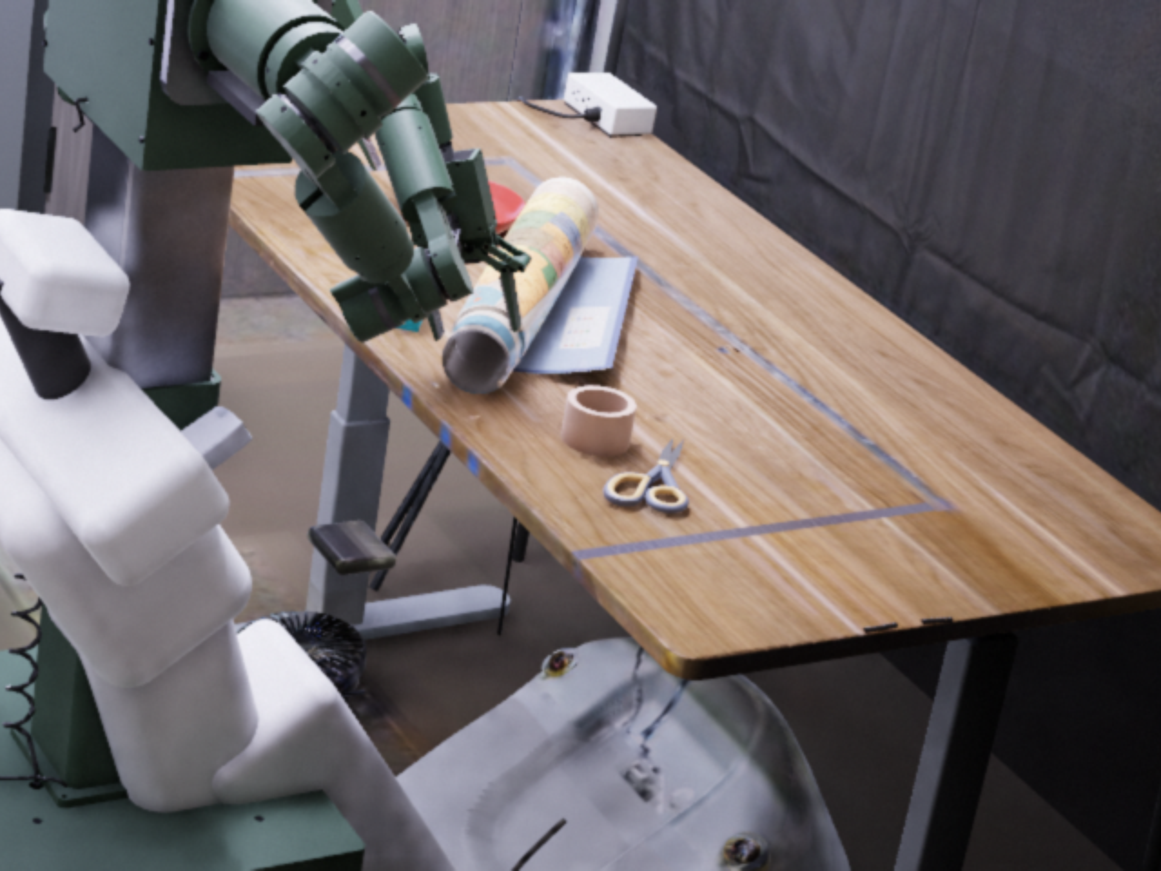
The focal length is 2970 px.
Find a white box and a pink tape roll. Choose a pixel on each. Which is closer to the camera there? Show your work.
White box: at (634, 113), depth ≈ 426.9 cm
Pink tape roll: at (594, 418), depth ≈ 331.0 cm
Depths: 331.0 < 426.9
Answer: pink tape roll
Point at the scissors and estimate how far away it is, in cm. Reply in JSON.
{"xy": [672, 458], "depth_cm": 334.7}
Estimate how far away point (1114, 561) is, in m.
3.29
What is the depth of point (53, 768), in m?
3.58
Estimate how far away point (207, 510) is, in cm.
318.4
